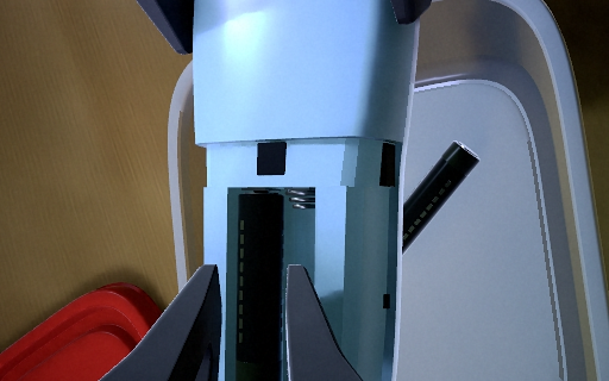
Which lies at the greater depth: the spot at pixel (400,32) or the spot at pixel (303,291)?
Looks like the spot at pixel (400,32).

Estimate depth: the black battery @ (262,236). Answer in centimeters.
14.3 cm.

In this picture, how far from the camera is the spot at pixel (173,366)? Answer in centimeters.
That's 9.3 cm.

